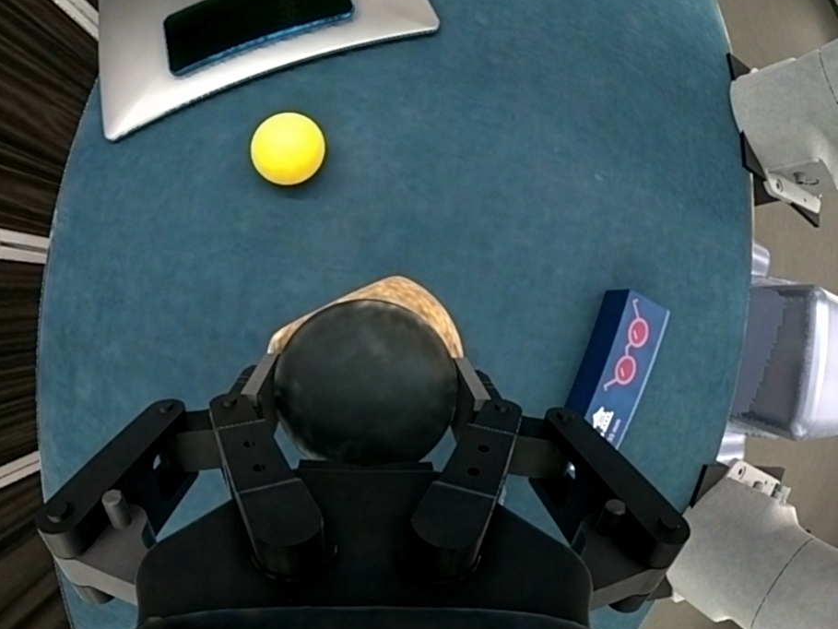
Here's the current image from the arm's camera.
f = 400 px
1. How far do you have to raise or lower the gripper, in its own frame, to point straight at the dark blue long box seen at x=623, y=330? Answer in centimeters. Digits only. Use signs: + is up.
-1.3
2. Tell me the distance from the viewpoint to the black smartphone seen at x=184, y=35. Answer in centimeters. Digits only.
24.9
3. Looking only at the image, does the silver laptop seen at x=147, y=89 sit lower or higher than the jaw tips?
higher
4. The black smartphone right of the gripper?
no
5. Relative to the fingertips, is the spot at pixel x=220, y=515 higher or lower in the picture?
lower
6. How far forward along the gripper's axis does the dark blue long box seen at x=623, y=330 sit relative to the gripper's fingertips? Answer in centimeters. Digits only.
9.8
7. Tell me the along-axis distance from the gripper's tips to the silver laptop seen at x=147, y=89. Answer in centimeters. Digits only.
17.4
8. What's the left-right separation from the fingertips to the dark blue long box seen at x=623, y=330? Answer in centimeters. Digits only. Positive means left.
-18.9
